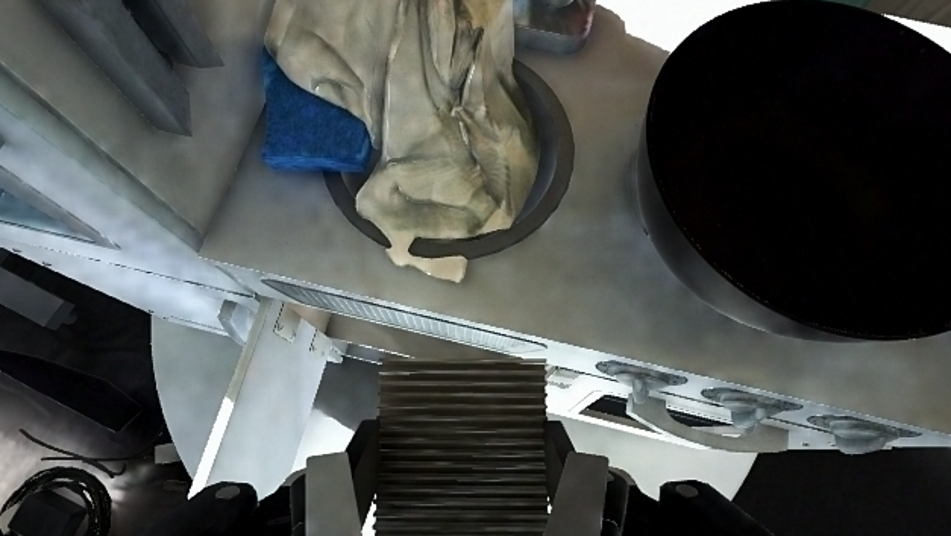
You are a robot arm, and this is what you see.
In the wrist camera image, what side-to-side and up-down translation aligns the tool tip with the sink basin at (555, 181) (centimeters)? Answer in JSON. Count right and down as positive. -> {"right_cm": 5.7, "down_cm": -10.0}
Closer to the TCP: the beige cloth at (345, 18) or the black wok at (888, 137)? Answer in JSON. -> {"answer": "beige cloth"}
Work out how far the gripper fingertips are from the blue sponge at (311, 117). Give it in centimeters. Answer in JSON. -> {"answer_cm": 22.2}
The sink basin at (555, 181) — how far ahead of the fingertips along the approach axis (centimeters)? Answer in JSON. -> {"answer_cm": 15.8}
